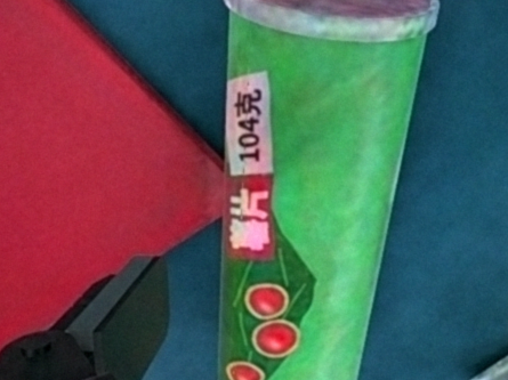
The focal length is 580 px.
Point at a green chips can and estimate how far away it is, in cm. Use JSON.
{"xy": [305, 199], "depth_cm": 19.4}
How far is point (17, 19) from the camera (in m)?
0.211
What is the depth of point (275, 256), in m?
0.207
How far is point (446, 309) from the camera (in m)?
0.323
